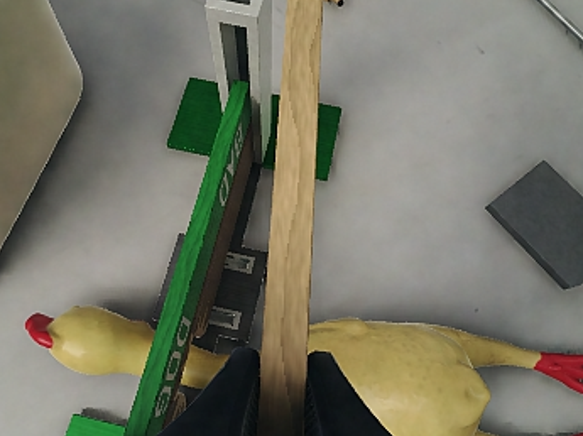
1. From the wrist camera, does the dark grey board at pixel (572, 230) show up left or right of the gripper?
Right, judging by the image.
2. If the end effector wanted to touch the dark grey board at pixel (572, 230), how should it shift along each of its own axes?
It's 210 mm to the right, 35 mm down and 249 mm forward.
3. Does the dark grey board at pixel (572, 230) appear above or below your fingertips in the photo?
In the photo, the dark grey board at pixel (572, 230) is above the fingertips.
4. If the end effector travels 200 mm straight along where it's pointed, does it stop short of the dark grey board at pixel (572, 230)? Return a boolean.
true
